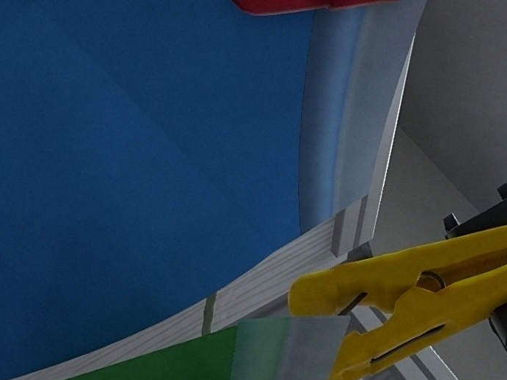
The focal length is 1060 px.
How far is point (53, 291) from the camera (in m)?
0.130
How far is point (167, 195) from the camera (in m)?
0.130
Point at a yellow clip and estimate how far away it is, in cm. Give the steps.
Position in the image: (435, 305)
Edge pixels: (400, 250), (444, 339)
Apparent span = √((444 − 400)² + (339 − 250)²) = 99 px
Actual span ≈ 2.2 cm
Distance from the camera = focal length × actual span ÷ apparent span = 1060 × 2.2 ÷ 99 = 23.6 cm
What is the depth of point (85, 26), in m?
0.105
